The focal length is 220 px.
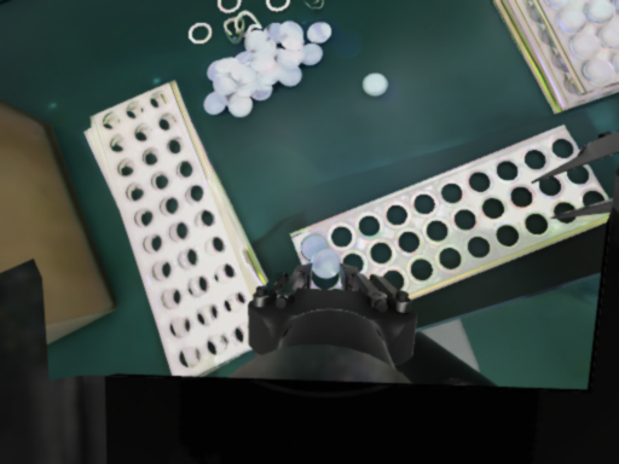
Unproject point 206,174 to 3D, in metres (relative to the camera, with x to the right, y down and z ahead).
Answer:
(-0.129, -0.072, 0.281)

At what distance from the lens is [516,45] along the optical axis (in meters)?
0.291

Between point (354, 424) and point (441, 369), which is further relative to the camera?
point (441, 369)

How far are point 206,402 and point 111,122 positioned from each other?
0.423 meters

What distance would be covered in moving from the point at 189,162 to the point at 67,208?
15.3cm

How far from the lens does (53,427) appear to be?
0.54 inches

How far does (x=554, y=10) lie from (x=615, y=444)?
0.472 meters

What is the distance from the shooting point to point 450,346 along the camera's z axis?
80.4cm

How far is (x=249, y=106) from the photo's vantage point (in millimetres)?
294

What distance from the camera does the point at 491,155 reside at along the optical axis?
27.0cm

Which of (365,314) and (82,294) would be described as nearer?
(365,314)

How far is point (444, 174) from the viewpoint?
27.0 centimetres

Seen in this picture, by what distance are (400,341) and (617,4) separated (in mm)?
482

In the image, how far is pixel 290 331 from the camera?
0.308ft

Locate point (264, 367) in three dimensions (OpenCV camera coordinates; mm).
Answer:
(-10, 29, 49)

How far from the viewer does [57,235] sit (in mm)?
248

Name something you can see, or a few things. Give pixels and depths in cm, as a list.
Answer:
- white perforated sheet (163,315): 26.4 cm
- white holed sheet (360,245): 26.5 cm

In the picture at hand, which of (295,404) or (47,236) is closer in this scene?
(295,404)
